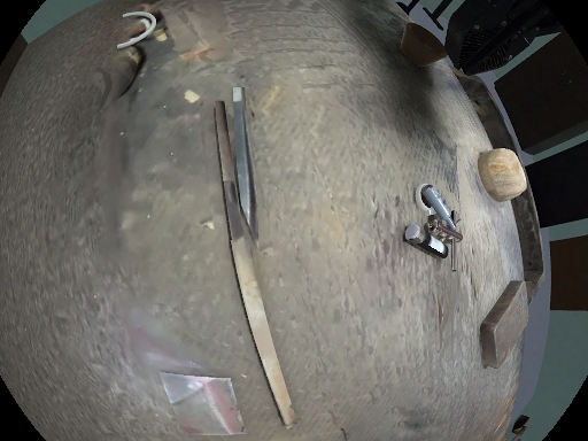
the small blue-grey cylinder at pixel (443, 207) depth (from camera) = 139 millimetres.
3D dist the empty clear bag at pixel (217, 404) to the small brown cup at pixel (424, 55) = 351 millimetres.
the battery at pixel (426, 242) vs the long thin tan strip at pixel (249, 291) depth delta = 21 millimetres.
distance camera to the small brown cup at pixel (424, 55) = 173 millimetres.
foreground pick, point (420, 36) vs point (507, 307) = Point (507, 307).
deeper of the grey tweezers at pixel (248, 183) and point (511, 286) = Point (511, 286).
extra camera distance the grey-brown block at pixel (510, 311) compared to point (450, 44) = 25 millimetres.
